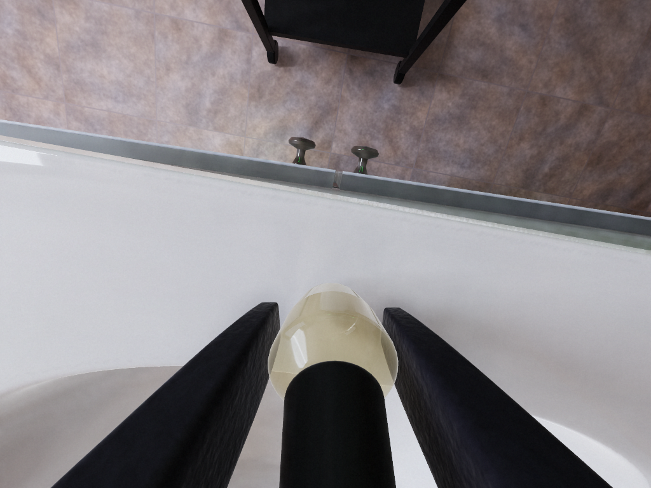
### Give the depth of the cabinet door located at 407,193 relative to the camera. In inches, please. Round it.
8 inches

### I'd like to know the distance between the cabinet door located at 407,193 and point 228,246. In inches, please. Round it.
7 inches

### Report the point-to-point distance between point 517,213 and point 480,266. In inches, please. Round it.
7 inches

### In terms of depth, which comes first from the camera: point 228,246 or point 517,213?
point 228,246

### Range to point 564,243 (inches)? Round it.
3 inches

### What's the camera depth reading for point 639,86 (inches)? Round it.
31 inches

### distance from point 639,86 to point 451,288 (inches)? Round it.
52 inches

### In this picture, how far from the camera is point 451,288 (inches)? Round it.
4 inches

